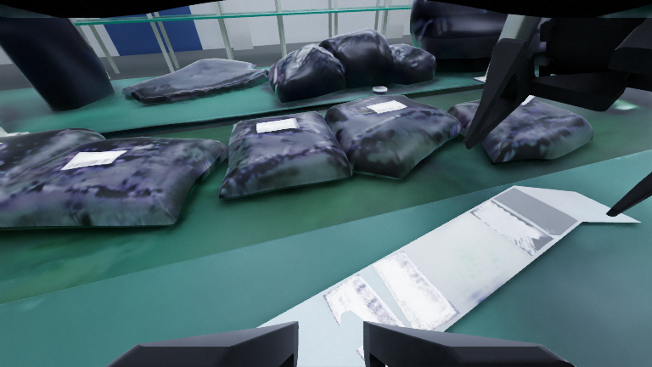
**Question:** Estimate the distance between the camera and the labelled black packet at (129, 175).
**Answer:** It's 0.256 m away.

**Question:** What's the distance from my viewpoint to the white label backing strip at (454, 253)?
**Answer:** Estimated at 0.194 m.

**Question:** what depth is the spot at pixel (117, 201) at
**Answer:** Roughly 0.239 m.

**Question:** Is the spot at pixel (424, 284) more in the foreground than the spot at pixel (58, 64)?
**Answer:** yes

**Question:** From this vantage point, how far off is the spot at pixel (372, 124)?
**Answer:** Approximately 0.327 m.

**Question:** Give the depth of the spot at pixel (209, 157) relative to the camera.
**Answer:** 0.316 m, roughly.

